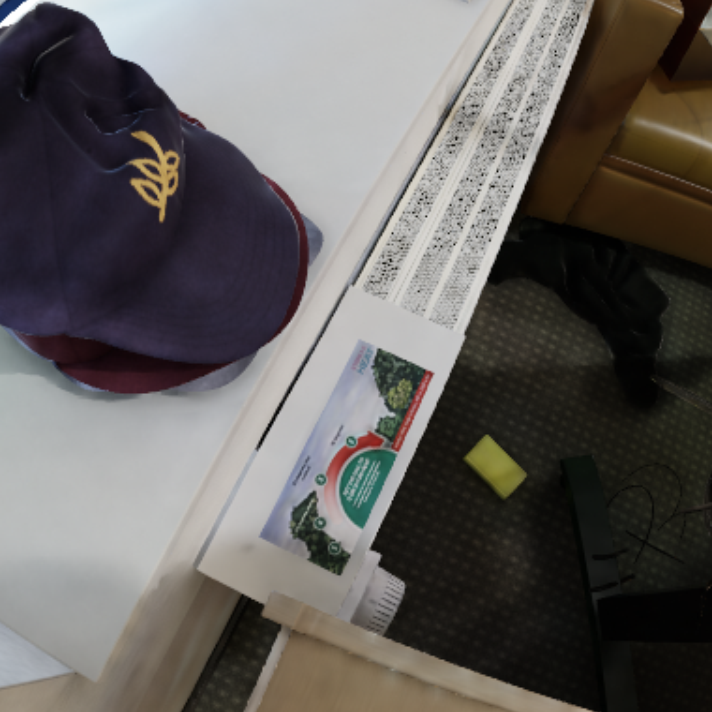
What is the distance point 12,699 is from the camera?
22.1 centimetres

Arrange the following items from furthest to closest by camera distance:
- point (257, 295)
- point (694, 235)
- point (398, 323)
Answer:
point (694, 235) → point (398, 323) → point (257, 295)

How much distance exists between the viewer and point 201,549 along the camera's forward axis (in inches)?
19.29

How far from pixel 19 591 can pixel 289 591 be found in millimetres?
233

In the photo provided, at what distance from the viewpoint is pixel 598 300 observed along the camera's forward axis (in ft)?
4.31

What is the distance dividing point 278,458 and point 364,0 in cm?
44.7

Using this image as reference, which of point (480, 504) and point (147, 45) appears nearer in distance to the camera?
point (147, 45)

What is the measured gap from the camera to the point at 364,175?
0.45 meters

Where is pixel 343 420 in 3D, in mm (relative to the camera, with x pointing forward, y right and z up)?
(545, -11, -57)

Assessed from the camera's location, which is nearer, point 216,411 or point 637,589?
point 216,411

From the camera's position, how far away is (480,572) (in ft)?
3.58

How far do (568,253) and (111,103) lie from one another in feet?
4.05

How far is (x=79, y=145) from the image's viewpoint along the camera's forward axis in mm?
288

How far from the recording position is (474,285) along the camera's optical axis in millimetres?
614

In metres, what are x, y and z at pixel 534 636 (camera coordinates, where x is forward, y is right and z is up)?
(1.047, 0.344, -0.519)

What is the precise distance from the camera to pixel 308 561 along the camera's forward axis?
0.49m

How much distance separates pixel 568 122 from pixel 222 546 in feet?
3.12
